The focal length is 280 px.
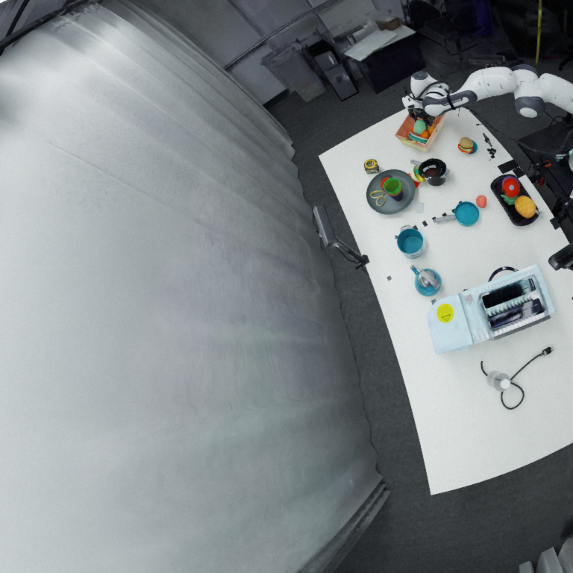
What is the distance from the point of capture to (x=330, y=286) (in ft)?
6.73

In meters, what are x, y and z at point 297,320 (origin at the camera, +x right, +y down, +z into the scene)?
(0.056, 0.174, 1.432)

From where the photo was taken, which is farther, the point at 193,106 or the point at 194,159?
the point at 193,106

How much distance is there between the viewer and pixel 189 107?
4.203 feet

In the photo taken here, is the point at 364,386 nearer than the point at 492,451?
No

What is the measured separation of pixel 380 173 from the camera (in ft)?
4.11

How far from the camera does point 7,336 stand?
13.64 inches

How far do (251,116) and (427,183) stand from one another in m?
1.74

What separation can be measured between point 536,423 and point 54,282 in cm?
157.5

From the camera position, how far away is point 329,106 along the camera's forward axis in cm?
267.1

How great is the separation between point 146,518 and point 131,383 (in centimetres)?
33.9

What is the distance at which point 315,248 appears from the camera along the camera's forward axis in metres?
2.05

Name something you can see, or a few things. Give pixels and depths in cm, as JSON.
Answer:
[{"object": "office chair", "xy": [456, 18], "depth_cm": 120.9}, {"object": "light blue toy appliance", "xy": [448, 329], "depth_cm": 79.7}, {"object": "teal kettle", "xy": [437, 287], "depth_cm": 97.8}, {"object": "orange plush pineapple", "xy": [523, 206], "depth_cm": 81.3}, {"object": "large grey dish", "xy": [389, 204], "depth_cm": 122.2}, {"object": "teal pot", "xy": [410, 248], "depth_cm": 113.1}]

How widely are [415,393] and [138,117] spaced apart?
5.347 feet

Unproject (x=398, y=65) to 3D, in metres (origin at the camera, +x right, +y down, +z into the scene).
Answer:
(1.129, -2.239, 2.057)

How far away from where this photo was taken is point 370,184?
1.28 metres

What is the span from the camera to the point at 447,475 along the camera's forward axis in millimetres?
806

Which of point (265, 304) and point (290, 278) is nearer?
point (265, 304)
